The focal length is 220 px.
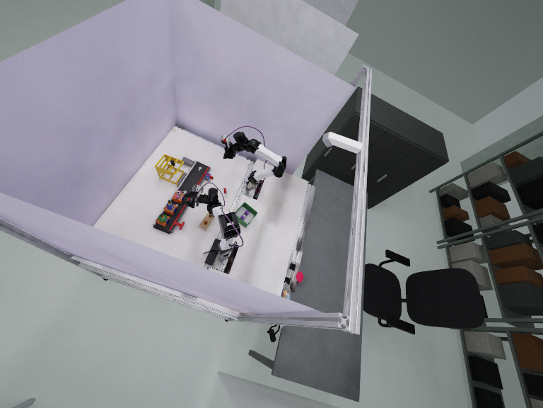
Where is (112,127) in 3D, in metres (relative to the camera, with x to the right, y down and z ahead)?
(-0.811, -0.388, 1.102)

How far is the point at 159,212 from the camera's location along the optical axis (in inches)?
57.54

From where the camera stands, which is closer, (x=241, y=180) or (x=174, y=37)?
(x=174, y=37)

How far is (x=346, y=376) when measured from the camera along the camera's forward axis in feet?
4.64

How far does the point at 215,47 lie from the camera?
49.80 inches

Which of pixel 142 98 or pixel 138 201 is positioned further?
pixel 138 201

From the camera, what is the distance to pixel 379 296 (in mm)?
2051

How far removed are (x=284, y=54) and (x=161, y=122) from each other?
3.212 feet

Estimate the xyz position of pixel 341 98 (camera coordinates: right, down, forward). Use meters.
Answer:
(0.422, -0.636, 1.306)

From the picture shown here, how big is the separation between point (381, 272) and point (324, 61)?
80.37 inches

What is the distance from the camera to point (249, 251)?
60.63 inches

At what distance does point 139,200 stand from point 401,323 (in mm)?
2207

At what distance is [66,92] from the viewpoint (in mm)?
789

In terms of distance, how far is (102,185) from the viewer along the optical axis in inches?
48.21

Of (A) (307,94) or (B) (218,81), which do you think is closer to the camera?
(A) (307,94)

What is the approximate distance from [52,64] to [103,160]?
0.52 meters

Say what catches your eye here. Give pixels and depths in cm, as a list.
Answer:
- bin (238, 212): 164.0 cm

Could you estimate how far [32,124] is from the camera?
727 millimetres
